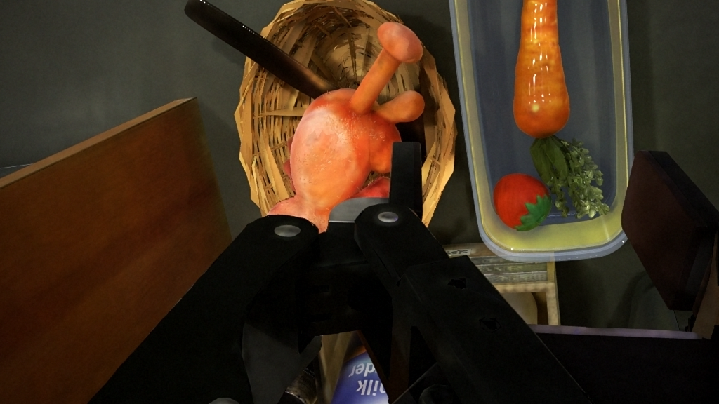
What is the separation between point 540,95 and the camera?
1.574ft

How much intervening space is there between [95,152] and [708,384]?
1.450ft

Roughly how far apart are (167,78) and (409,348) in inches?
21.55

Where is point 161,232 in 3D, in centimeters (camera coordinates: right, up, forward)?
(-15.9, -2.5, 53.1)

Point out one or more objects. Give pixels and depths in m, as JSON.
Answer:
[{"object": "red toy fruit", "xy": [522, 205], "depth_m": 0.510}, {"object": "dark utensil", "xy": [280, 69], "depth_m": 0.501}, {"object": "orange carrot", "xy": [545, 97], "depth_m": 0.479}]

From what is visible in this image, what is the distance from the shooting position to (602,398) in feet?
0.282

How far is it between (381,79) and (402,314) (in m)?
0.374

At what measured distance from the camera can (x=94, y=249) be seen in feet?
1.486

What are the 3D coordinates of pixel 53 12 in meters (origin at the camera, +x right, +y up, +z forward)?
(-0.280, 0.174, 0.604)

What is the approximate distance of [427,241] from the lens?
0.115m

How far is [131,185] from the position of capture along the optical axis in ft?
1.634

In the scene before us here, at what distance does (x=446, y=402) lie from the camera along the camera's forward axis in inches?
3.39

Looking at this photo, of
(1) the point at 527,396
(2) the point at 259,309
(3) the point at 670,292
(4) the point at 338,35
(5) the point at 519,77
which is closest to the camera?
(1) the point at 527,396

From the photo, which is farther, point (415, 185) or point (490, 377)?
point (415, 185)

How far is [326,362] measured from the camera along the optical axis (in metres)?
0.571

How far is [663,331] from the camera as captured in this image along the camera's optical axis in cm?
10.0

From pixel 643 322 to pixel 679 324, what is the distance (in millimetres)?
32

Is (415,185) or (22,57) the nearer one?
(415,185)
